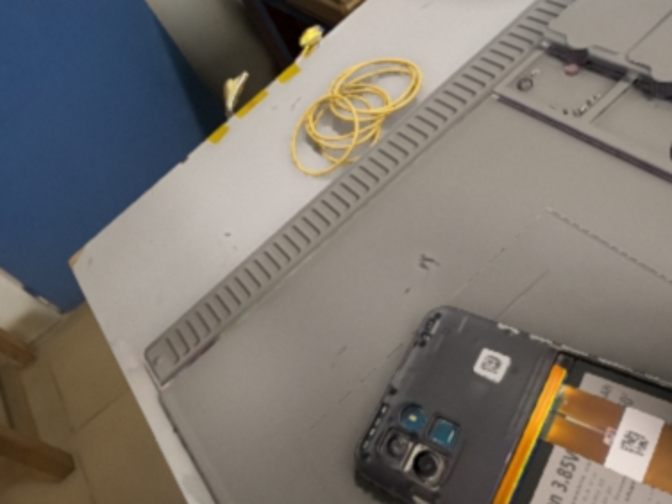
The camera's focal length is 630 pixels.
What's the distance to the point at (478, 95) from the camera position? I need it in cm.
Looks like 31.8 centimeters.
Estimate the camera's range to the point at (669, 358). I need it in cm.
It's about 22.7 centimeters away.
How far does the point at (644, 479) lie from the point of view of this shot? I need it in cm.
The point at (644, 479) sits about 20.4 centimeters away.
